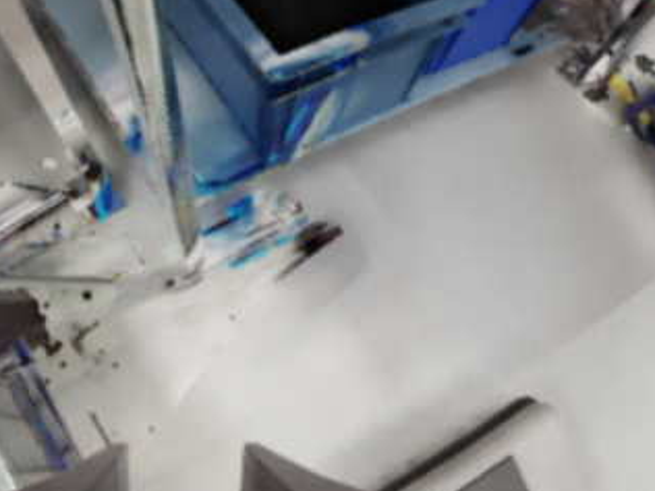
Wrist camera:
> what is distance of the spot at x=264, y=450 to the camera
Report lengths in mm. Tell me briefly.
Seen from the camera, the spot at x=264, y=450 lies at a depth of 100 mm.
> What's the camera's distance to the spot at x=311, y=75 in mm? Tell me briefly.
The depth of the spot at x=311, y=75 is 744 mm.
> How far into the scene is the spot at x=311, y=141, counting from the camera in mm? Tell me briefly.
The spot at x=311, y=141 has a depth from the camera of 986 mm.
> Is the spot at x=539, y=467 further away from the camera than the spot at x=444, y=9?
Yes.
